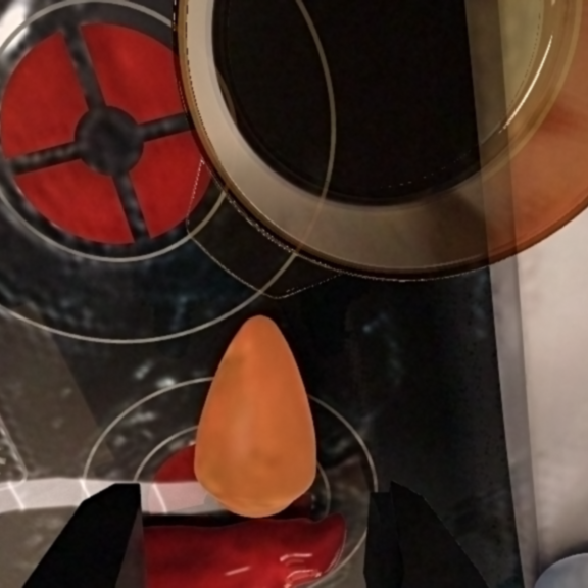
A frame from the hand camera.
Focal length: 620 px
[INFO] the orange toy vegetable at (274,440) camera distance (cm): 14.7
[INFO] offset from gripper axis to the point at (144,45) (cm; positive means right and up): (-2.5, 9.4)
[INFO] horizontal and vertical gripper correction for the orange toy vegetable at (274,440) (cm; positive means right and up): (0.4, 0.7)
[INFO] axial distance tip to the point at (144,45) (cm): 4.4
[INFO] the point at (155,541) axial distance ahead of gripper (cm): 3.3
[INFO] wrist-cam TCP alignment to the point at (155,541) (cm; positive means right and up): (-2.9, -4.0)
